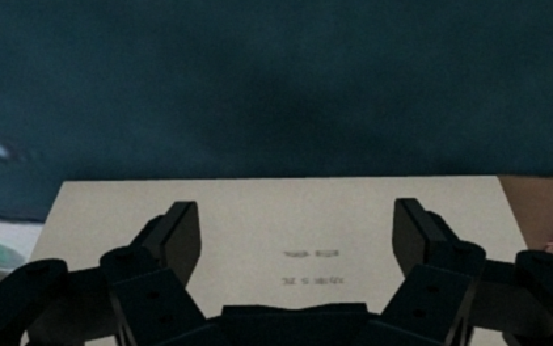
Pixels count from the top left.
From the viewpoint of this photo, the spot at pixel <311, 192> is 18.7 centimeters away.
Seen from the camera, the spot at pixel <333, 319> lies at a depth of 8.3 centimeters.
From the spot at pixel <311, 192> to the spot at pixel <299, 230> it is 2.1 centimeters.
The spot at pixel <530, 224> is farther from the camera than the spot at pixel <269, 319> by 12.6 centimeters.
